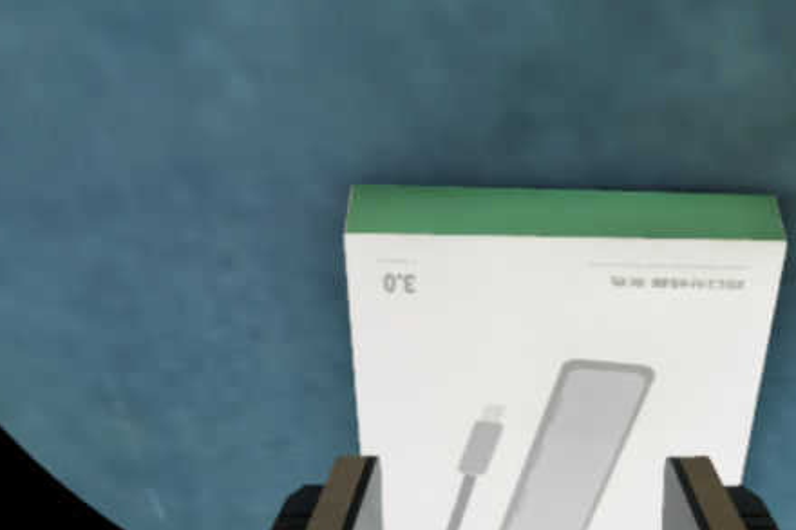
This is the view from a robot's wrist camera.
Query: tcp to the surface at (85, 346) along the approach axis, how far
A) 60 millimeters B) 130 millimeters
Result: B
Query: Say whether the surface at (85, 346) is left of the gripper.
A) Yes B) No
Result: A
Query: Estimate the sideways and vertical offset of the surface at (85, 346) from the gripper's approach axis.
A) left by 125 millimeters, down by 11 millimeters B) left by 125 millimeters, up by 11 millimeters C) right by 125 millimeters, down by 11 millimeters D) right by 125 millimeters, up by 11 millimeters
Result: A
